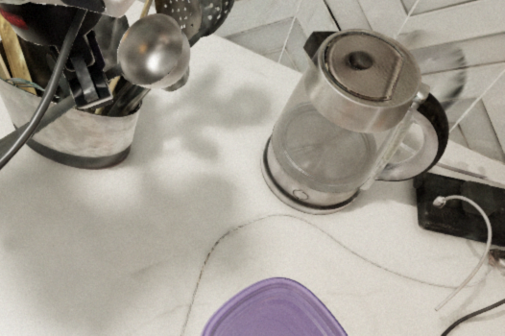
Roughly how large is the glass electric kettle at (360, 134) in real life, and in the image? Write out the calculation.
Physical size ≈ 23.7 cm
Edge pixels: (334, 204), (396, 40)
Apparent size = √((396 − 334)² + (204 − 40)²) = 175 px
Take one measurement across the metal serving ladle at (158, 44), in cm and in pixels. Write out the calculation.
Physical size ≈ 6.9 cm
Edge pixels: (138, 85), (172, 18)
Apparent size = √((172 − 138)² + (85 − 18)²) = 75 px
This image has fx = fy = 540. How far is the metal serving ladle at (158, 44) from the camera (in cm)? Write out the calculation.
Depth = focal length × physical size / apparent size = 540 × 6.9 / 75 = 49.7 cm
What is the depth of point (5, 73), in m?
0.700
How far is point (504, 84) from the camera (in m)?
0.761
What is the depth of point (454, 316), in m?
0.720
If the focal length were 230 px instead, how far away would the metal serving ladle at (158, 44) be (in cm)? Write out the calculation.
Depth = focal length × physical size / apparent size = 230 × 6.9 / 75 = 21.2 cm
